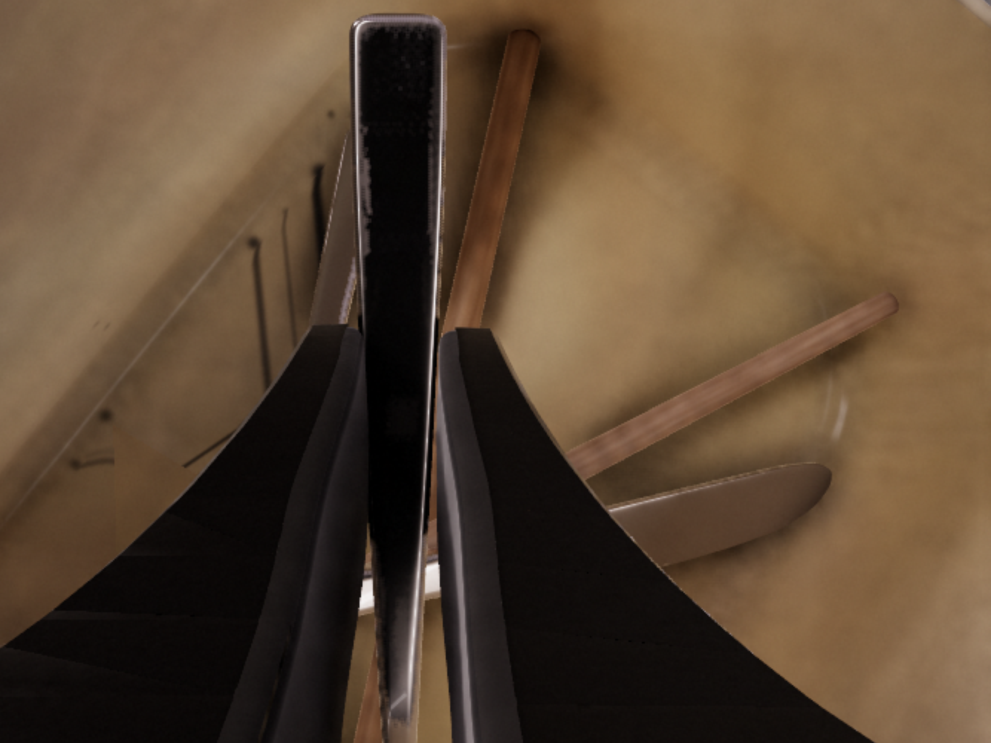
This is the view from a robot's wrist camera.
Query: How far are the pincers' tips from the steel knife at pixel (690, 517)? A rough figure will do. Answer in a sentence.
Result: The steel knife at pixel (690, 517) is 0.13 metres away.
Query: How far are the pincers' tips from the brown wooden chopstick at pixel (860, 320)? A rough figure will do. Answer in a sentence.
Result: The brown wooden chopstick at pixel (860, 320) is 0.14 metres away.
